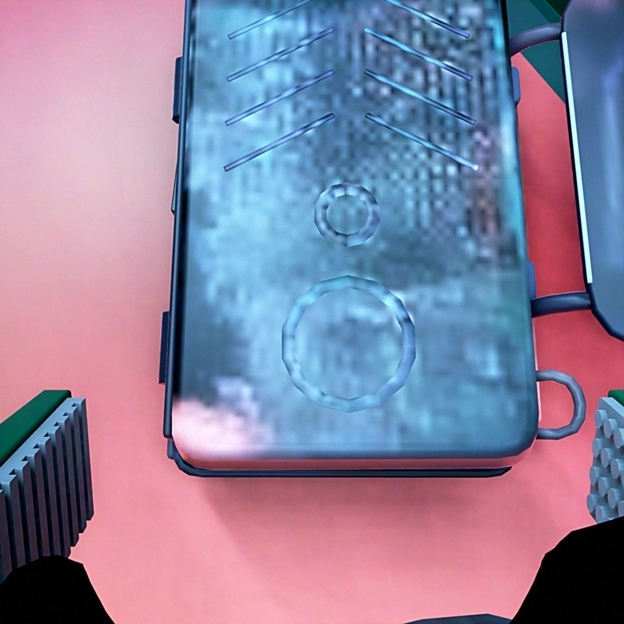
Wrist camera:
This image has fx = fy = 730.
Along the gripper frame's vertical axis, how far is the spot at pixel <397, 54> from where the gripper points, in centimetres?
Up 7.3 cm.
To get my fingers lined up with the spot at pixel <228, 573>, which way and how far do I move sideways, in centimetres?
Left 2.7 cm.
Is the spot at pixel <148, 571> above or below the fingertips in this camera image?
Below.
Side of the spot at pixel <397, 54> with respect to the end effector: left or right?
Right.
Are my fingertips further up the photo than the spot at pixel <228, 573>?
Yes.
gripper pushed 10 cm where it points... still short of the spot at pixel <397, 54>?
No.
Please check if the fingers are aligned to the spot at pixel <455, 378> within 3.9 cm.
Yes.
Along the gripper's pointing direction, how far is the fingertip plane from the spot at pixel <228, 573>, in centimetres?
Approximately 3.7 cm.
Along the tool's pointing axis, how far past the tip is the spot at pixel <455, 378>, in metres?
Approximately 0.012 m.
